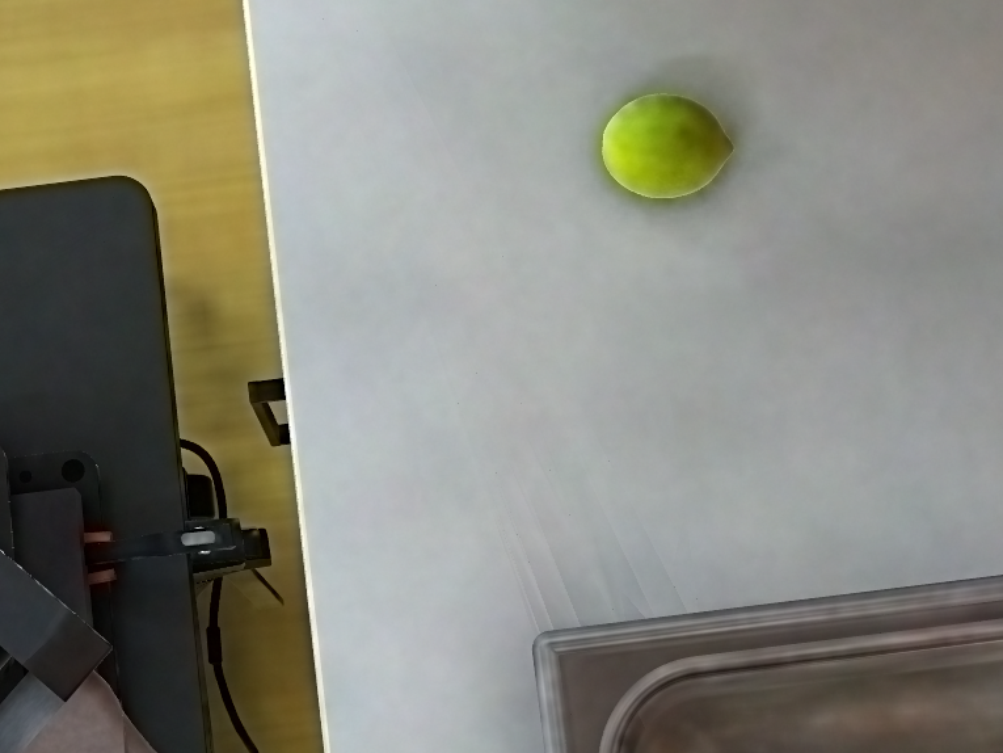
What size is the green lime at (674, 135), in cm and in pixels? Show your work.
Physical size ~ 5.9 cm
Edge pixels: (624, 186), (704, 106)
Size in the image = sqrt((704 - 624)**2 + (186 - 106)**2) = 113 px
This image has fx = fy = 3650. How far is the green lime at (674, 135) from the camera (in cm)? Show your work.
Depth = focal length * physical size / size in the image = 3650 * 5.9 / 113 = 190.6 cm
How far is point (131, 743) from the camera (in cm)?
146.4
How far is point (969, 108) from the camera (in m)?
1.915
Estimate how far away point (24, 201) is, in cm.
198.6
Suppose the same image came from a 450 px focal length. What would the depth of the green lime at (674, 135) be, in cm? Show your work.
Depth = focal length * physical size / size in the image = 450 * 5.9 / 113 = 23.5 cm
